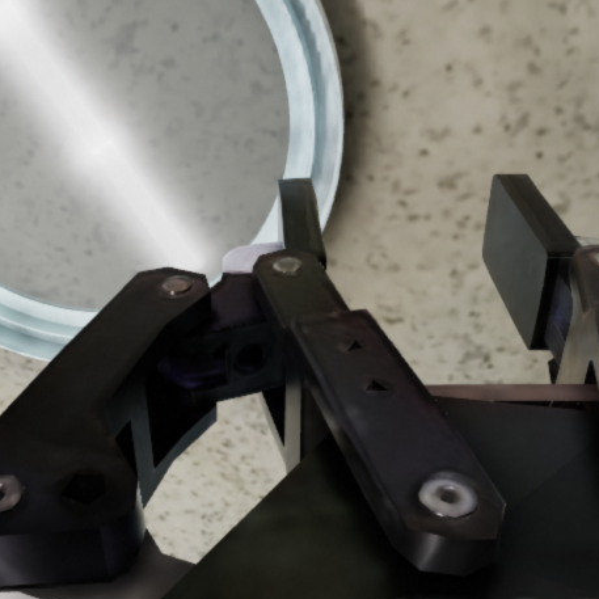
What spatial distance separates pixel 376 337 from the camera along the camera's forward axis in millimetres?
102

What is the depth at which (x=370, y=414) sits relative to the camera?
0.089 meters

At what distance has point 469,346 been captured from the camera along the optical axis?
28.6 cm

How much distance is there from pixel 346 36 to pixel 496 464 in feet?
0.567

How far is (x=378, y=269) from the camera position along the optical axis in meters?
0.273

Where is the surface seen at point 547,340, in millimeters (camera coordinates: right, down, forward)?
(45, 7, 144)

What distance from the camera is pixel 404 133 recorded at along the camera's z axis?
247mm

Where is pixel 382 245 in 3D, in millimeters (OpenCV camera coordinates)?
(28, -19, 268)

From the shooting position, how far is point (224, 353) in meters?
0.127

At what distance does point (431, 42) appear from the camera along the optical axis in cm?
23.3

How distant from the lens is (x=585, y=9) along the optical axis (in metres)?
0.225

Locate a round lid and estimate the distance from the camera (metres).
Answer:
[22, 77], 0.244 metres
